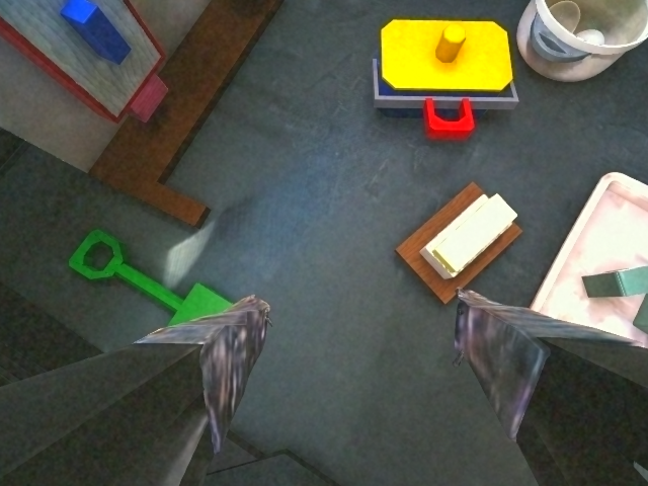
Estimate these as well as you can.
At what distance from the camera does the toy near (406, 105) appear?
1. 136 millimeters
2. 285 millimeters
2.
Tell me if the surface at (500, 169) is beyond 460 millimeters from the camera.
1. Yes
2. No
2.
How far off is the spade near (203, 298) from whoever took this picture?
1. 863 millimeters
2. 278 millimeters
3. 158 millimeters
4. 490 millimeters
2.
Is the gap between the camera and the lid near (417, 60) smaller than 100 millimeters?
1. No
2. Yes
1.
